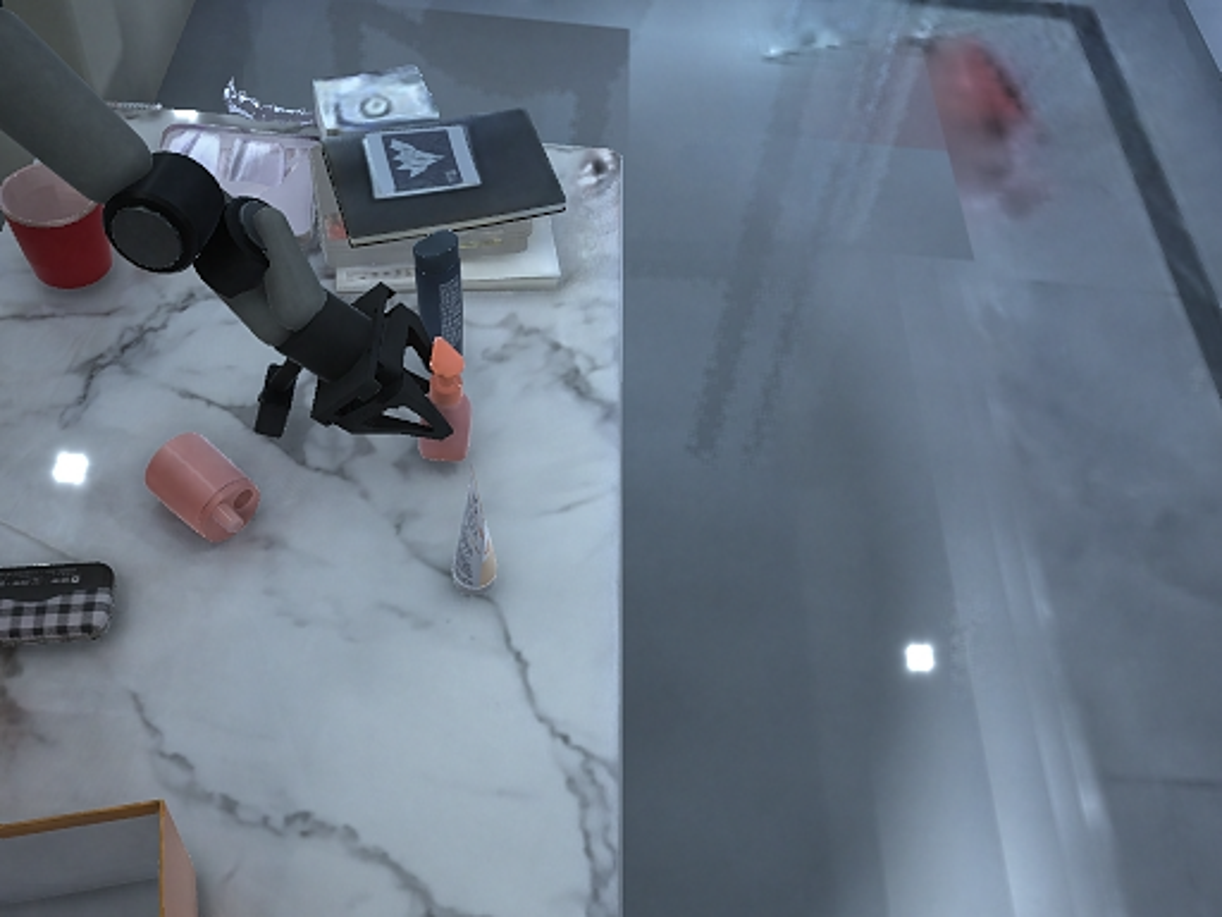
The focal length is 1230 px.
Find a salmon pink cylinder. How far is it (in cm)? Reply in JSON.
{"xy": [235, 497], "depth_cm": 89.9}
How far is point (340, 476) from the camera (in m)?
0.97
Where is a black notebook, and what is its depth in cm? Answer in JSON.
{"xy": [437, 185], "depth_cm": 111.4}
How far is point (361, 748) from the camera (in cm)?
83.5
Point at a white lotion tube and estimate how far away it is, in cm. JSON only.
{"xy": [480, 550], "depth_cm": 85.5}
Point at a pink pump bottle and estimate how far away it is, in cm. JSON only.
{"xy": [440, 390], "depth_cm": 92.5}
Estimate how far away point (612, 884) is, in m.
0.80
